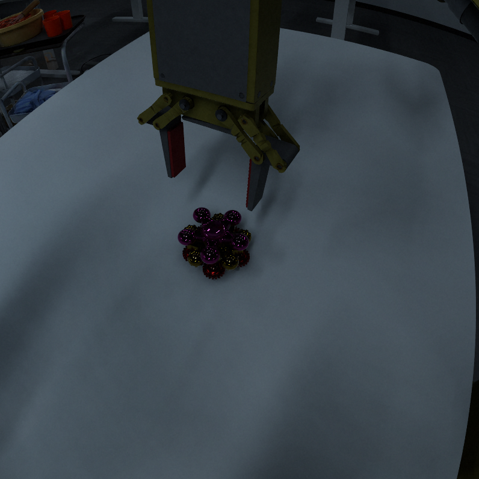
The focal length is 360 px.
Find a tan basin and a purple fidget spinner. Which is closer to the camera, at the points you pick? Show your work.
Tan basin: at (29, 29), depth ≈ 119.4 cm
Purple fidget spinner: at (204, 234), depth ≈ 36.7 cm
Comparison: 36.7 < 119.4
Answer: purple fidget spinner
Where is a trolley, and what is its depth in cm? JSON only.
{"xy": [12, 117], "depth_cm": 141.3}
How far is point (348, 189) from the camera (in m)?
0.46
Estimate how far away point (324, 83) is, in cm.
66.1
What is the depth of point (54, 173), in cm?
51.3
